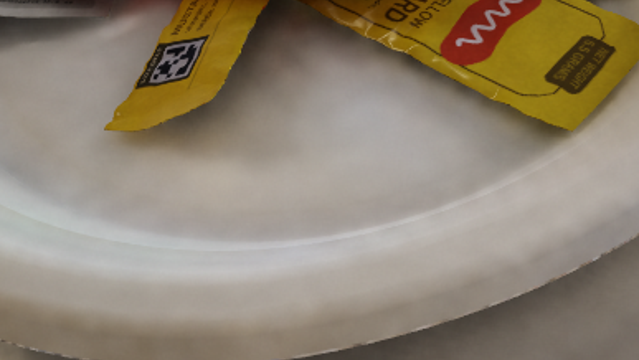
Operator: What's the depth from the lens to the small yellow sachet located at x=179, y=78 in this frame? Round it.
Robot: Roughly 17 centimetres from the viewpoint.
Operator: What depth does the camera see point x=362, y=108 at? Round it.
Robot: Roughly 17 centimetres.
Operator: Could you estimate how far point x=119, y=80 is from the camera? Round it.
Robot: Close to 18 centimetres.
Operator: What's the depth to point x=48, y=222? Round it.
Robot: Maybe 14 centimetres.
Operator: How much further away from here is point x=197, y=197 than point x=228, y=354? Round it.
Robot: Close to 4 centimetres.
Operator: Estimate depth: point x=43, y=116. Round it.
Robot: It's 18 centimetres away.
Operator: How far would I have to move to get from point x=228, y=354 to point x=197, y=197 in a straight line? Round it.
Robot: Around 5 centimetres.
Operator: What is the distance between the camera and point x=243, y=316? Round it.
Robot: 12 centimetres from the camera.
